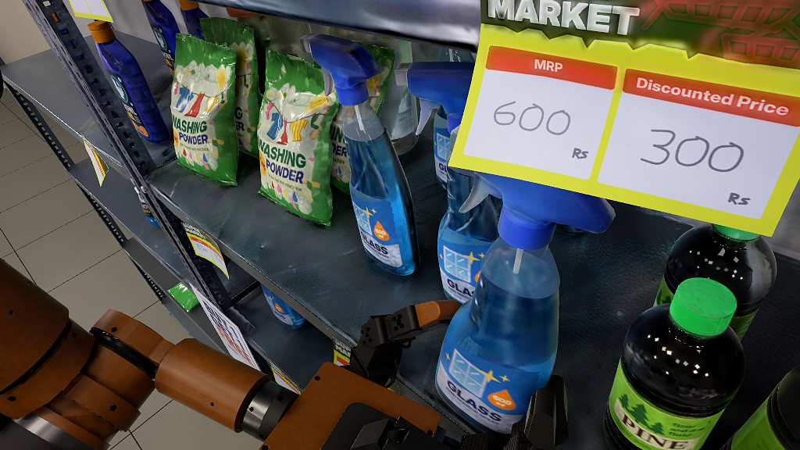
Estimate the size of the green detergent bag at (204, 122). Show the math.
True span ≈ 22.2 cm
Edges: (202, 39), (206, 178)
Apparent span = √((206 - 202)² + (178 - 39)²) = 139 px
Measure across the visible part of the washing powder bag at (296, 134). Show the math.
True span ≈ 21.1 cm
Edges: (292, 211), (301, 58)
Apparent span = √((301 - 292)² + (211 - 58)²) = 153 px
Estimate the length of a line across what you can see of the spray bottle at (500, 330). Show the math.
True span ≈ 7.7 cm
Edges: (457, 309), (555, 358)
Apparent span = √((555 - 457)² + (358 - 309)²) = 110 px
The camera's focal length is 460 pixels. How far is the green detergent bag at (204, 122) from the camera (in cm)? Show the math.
Depth = focal length × true span / apparent span = 460 × 22.2 / 139 = 73.5 cm
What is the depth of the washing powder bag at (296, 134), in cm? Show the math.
Depth = focal length × true span / apparent span = 460 × 21.1 / 153 = 63.4 cm
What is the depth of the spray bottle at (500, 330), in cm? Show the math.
Depth = focal length × true span / apparent span = 460 × 7.7 / 110 = 32.2 cm
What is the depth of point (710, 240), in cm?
34.6
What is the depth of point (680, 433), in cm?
31.7
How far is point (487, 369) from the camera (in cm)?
34.0
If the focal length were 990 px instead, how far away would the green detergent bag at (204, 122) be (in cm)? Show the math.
Depth = focal length × true span / apparent span = 990 × 22.2 / 139 = 158.1 cm
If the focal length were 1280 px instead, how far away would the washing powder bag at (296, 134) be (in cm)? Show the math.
Depth = focal length × true span / apparent span = 1280 × 21.1 / 153 = 176.5 cm
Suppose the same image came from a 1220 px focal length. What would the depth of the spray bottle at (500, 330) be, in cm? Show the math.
Depth = focal length × true span / apparent span = 1220 × 7.7 / 110 = 85.4 cm
